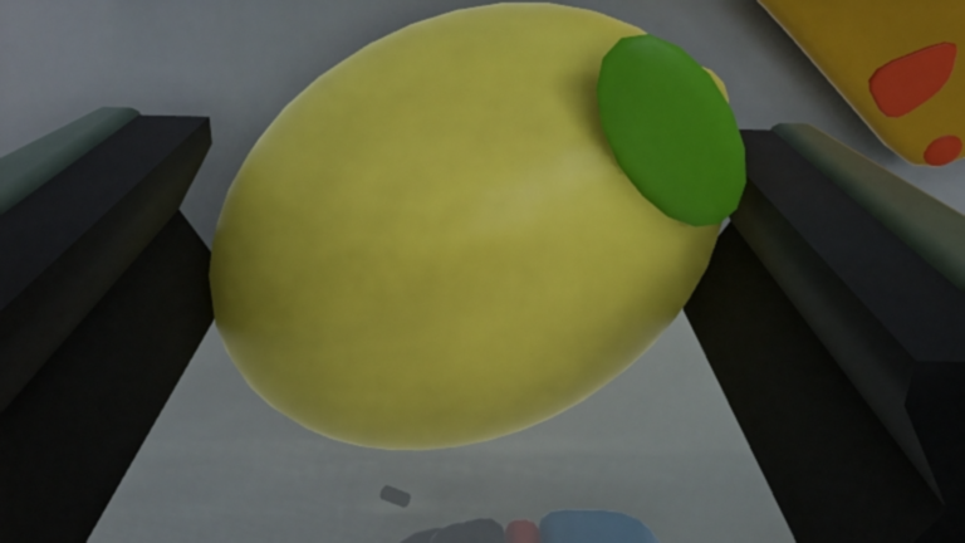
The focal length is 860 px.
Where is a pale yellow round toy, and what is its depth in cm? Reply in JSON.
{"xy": [442, 301], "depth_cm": 7.4}
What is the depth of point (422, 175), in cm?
7.2
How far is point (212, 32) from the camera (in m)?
0.116
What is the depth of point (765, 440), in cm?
7.3
